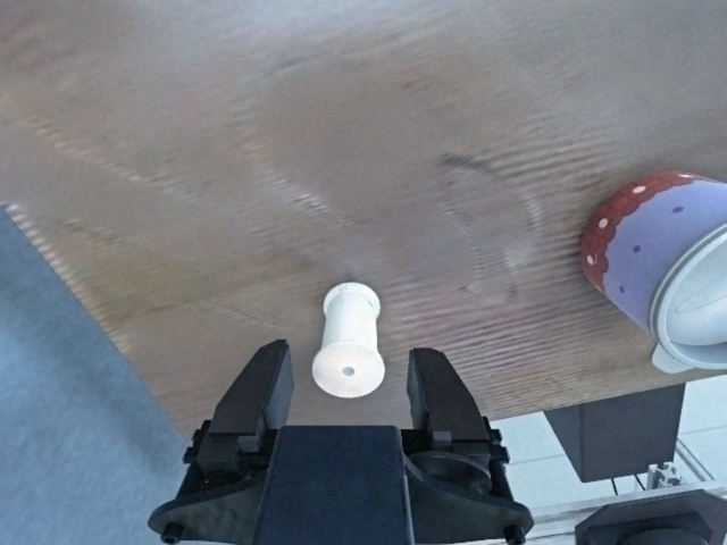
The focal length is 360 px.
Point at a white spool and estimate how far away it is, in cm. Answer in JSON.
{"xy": [356, 376], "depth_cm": 15.2}
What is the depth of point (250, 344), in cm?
20.8
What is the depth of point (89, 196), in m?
0.168
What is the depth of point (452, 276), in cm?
18.7
